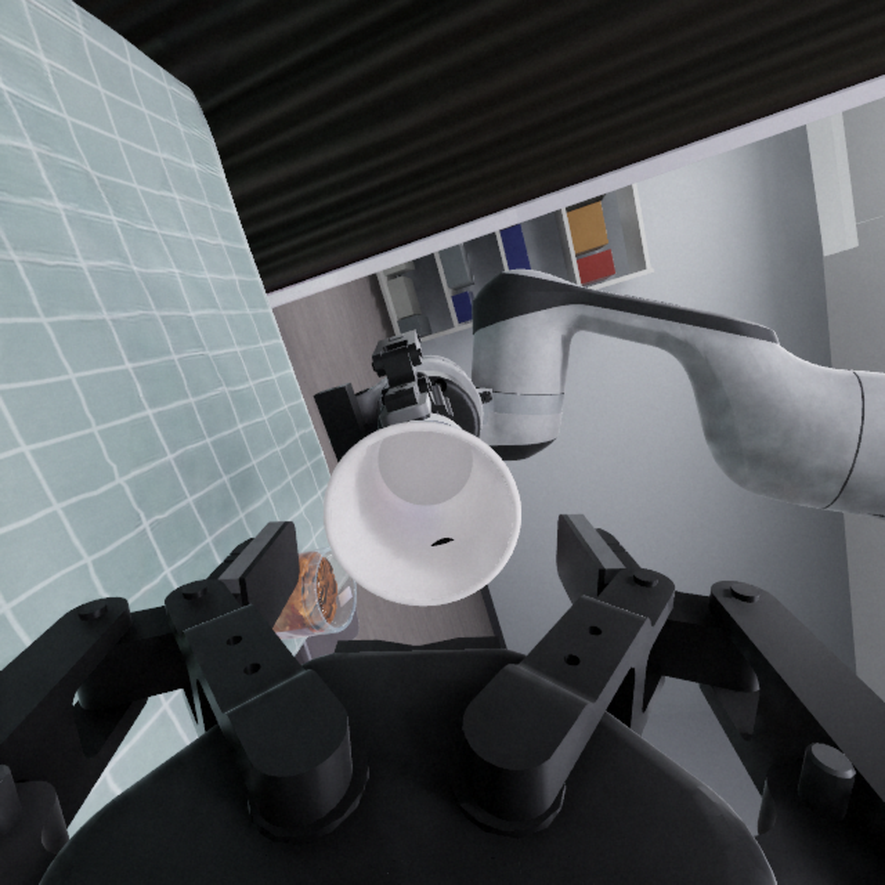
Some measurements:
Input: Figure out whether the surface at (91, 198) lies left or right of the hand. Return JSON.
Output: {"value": "left"}
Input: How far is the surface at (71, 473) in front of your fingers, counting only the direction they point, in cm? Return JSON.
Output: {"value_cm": 14.2}
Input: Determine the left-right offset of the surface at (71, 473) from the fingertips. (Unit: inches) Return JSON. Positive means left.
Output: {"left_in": 9.3}
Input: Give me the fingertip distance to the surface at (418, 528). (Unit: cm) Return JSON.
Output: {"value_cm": 7.2}
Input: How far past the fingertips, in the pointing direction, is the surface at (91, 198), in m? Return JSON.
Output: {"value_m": 0.253}
